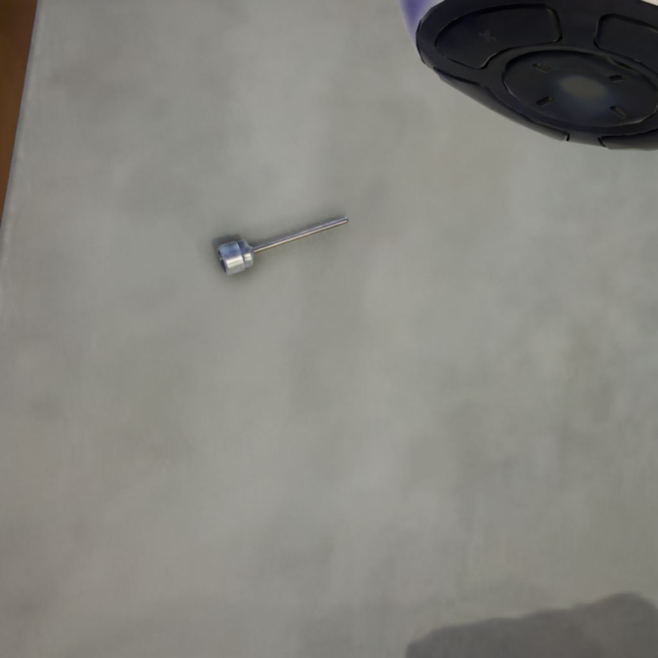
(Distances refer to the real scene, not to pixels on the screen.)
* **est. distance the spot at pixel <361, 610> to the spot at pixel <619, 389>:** 9.2 cm.
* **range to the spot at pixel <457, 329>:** 69.8 cm.
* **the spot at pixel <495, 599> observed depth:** 68.4 cm.
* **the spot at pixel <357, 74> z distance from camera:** 71.0 cm.
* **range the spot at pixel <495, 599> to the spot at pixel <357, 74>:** 14.9 cm.
